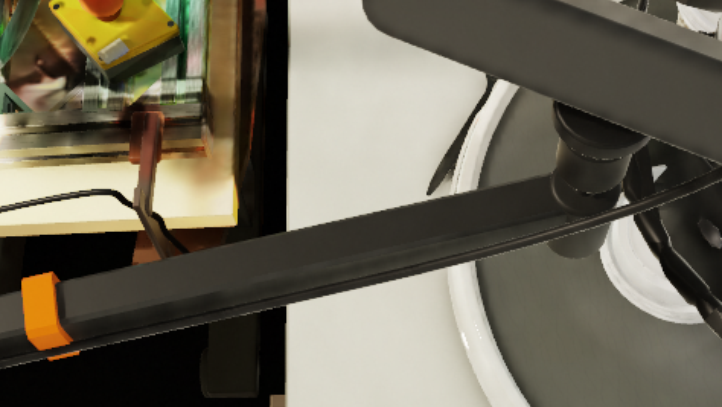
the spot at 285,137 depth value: 1834 millimeters
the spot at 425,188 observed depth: 831 millimeters
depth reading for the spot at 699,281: 493 millimeters
